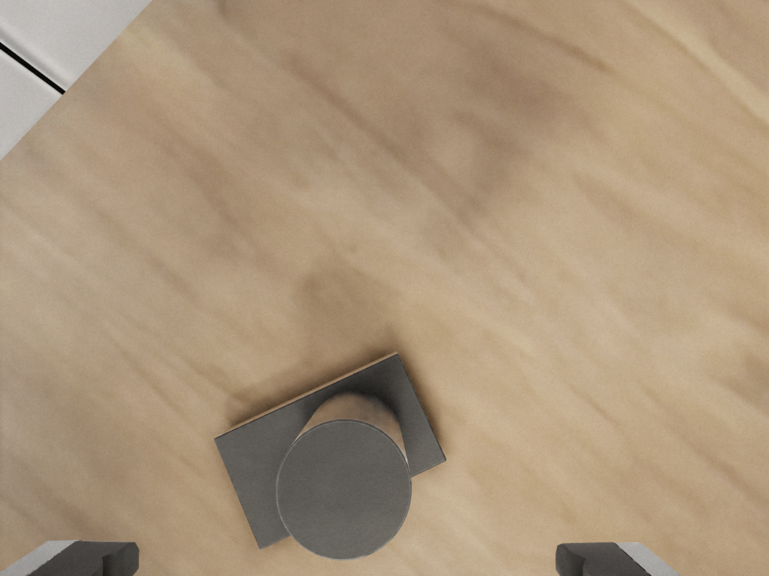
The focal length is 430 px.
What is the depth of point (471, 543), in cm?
17.6
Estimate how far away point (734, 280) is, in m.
0.188
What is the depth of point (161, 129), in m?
0.190
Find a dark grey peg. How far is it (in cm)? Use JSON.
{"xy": [357, 468], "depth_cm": 11.3}
